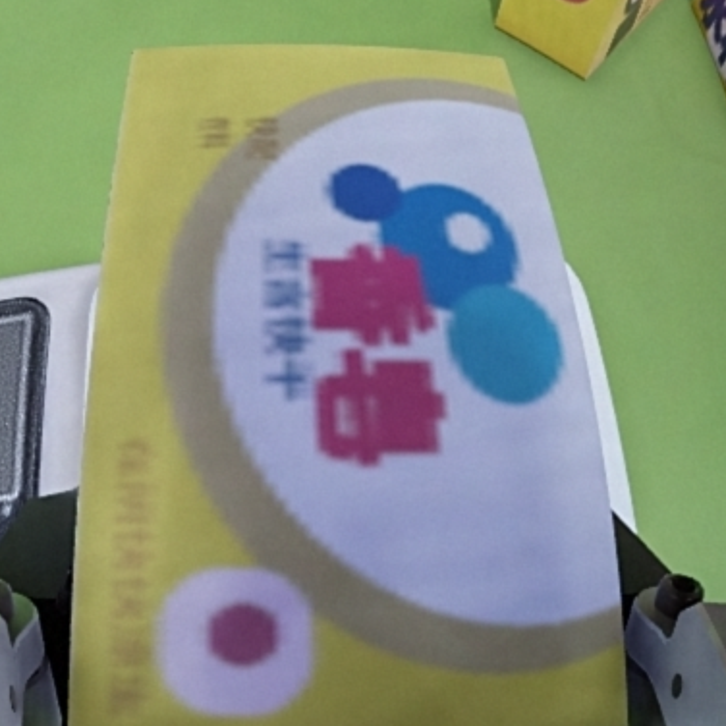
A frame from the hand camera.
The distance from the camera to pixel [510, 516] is 72 mm.
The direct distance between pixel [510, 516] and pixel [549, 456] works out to 8 mm.
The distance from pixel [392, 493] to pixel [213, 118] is 56 mm.
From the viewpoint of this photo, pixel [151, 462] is 69 mm away.
